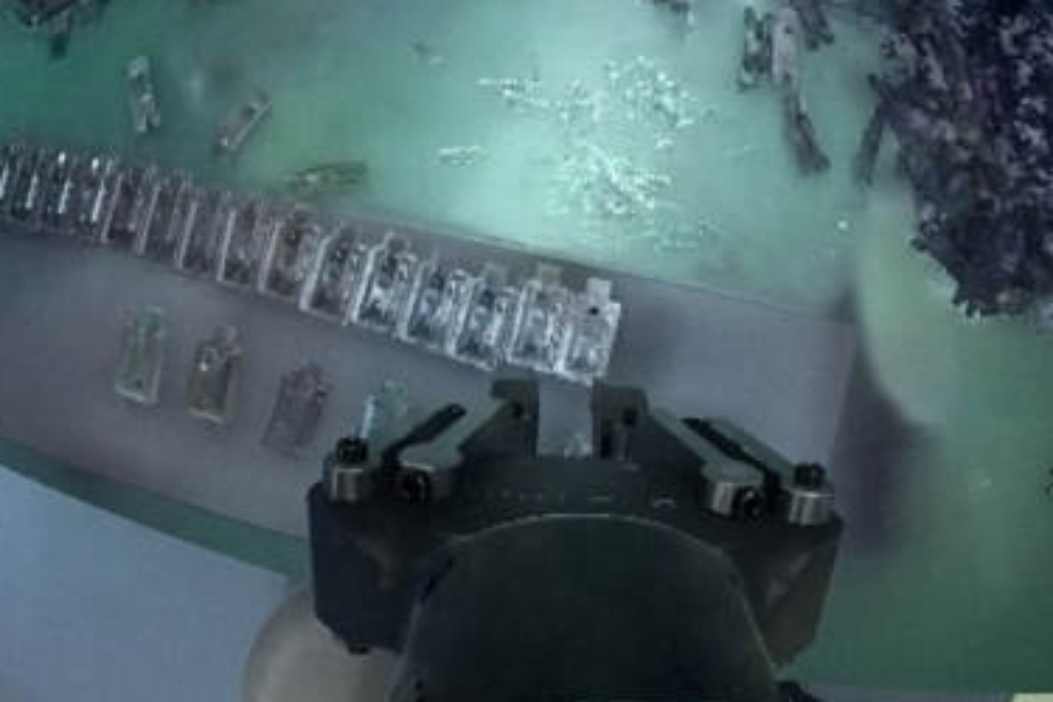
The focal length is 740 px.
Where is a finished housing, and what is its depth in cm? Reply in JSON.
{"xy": [327, 270], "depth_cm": 26.6}
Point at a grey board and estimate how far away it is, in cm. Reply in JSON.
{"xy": [63, 405], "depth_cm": 27.4}
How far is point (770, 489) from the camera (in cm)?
12.5
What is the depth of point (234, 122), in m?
0.269
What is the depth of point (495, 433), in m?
0.148
